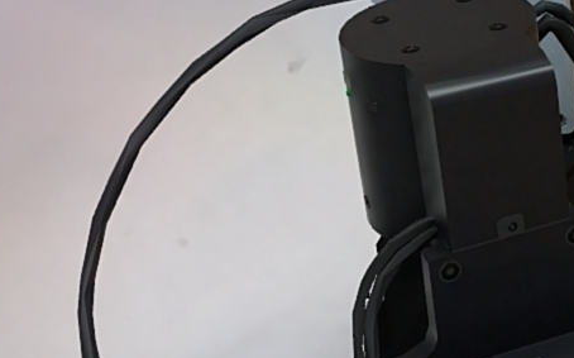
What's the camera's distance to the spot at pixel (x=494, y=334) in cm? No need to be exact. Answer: 47 centimeters
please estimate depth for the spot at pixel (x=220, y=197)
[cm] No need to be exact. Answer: 91 centimeters
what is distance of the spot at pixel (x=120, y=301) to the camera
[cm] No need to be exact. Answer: 88 centimeters
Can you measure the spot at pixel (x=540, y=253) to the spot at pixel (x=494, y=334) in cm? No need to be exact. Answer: 3 centimeters
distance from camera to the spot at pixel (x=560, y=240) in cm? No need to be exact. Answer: 47 centimeters
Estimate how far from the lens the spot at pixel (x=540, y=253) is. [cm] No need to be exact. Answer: 47 centimeters
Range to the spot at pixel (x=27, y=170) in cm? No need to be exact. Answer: 91 centimeters
